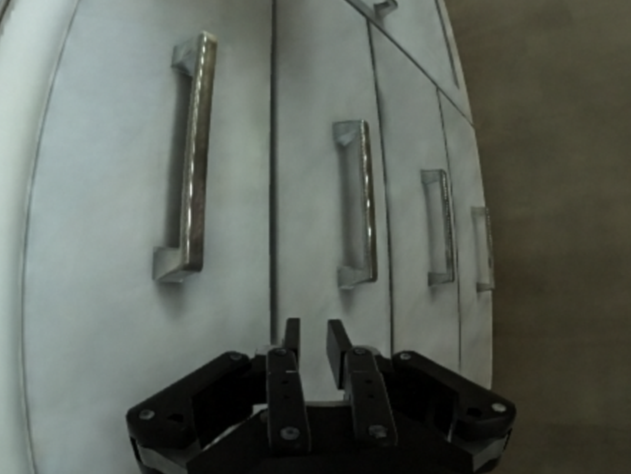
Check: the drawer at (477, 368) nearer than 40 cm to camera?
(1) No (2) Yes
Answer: 1
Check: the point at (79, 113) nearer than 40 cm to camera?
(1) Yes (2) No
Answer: 1
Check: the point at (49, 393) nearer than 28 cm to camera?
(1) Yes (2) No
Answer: 1
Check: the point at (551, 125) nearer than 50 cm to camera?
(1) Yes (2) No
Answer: 2
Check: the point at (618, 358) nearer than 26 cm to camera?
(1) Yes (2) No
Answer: 2
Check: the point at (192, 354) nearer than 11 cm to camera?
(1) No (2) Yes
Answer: 1
